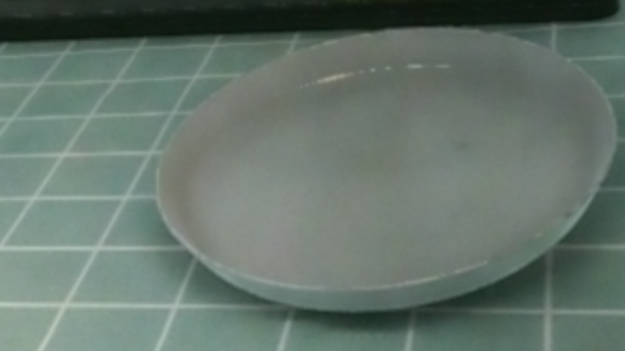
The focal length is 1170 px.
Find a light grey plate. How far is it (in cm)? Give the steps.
Location: (491, 135)
Edges: (156, 202), (617, 136)
Size in the image = sqrt((617 - 156)^2 + (202 - 136)^2) = 466 px
Physical size ≈ 18.6 cm
Distance = focal length * physical size / size in the image = 1170 * 18.6 / 466 = 46.7 cm
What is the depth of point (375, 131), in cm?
52.2
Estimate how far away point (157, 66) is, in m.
0.681
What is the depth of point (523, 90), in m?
0.521
